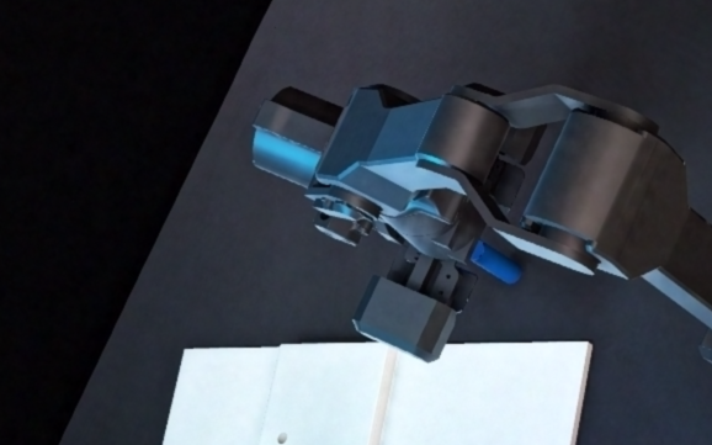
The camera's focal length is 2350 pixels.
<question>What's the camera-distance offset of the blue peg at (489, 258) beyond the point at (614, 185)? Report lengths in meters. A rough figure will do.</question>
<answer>0.5</answer>
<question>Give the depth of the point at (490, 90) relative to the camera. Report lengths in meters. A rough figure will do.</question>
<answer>1.6</answer>
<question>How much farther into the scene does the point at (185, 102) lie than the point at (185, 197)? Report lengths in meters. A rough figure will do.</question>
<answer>0.4</answer>
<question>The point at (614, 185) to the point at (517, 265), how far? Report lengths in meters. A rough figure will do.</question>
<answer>0.5</answer>
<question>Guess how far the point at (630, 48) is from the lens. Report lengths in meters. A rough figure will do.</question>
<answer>1.7</answer>
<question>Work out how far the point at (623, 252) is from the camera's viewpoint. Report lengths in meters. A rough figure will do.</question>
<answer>1.2</answer>
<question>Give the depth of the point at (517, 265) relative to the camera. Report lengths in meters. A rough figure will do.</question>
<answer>1.7</answer>
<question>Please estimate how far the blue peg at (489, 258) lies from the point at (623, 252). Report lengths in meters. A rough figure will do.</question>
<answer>0.5</answer>
